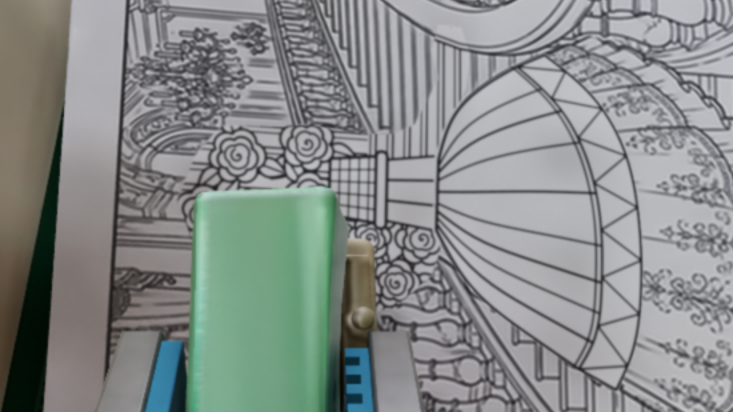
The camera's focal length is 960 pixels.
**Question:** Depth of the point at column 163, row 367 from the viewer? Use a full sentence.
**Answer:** The point at column 163, row 367 is at a depth of 12.7 cm.

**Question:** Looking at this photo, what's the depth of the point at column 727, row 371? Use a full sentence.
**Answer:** In camera coordinates, the point at column 727, row 371 has a depth of 26.3 cm.

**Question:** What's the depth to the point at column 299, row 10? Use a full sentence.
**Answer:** The z-distance from the camera to the point at column 299, row 10 is 25.6 cm.

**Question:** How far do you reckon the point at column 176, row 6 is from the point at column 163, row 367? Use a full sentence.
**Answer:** From the point at column 176, row 6 to the point at column 163, row 367 it is 14.4 cm.

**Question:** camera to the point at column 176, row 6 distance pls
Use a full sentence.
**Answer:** The camera's distance to the point at column 176, row 6 comes out to 24.8 cm.

